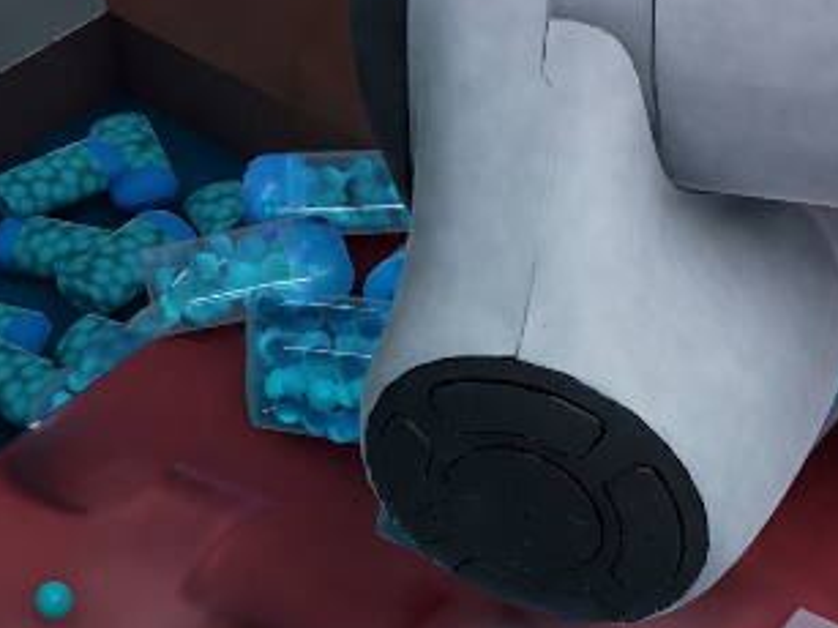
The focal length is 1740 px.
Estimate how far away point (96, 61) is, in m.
1.001
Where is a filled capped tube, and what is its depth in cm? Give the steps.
Pixel: (195, 271)
Endpoints: (147, 294), (305, 260)
Size in the image = sqrt((305 - 147)^2 + (294 - 260)^2) = 162 px
Actual size: about 5.5 cm
Distance from the camera = focal length * actual size / size in the image = 1740 * 5.5 / 162 = 59.1 cm
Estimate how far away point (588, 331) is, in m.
0.313
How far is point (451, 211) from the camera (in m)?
0.329
